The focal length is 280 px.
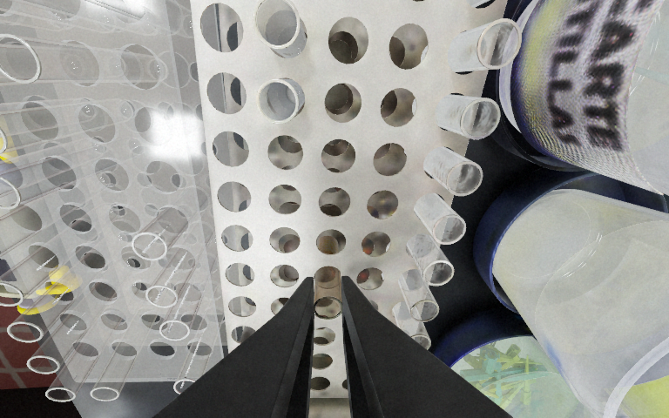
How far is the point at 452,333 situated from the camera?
8.55 inches

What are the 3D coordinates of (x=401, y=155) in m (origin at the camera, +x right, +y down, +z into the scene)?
(0.031, -0.025, 0.131)

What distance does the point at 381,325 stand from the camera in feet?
0.228

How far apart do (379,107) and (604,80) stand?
6.7cm

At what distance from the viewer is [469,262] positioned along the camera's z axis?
0.202 meters

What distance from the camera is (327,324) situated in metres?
0.137

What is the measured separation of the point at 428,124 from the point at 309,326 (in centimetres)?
8.4

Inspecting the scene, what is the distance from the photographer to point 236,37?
0.138m

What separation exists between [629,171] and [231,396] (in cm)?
13.1

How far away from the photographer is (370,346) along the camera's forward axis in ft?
0.198

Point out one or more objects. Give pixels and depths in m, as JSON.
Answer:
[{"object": "test tube", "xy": [324, 310], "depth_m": 0.113}]

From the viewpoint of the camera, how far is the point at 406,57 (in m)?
0.114

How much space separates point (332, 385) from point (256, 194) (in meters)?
0.119

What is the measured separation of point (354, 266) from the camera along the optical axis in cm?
12.4

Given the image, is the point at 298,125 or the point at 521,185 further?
the point at 521,185

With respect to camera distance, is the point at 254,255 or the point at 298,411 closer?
the point at 298,411

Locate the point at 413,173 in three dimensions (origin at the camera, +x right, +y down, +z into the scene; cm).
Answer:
(3.0, -1.4, 10.7)

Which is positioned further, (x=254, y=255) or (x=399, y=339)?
(x=254, y=255)
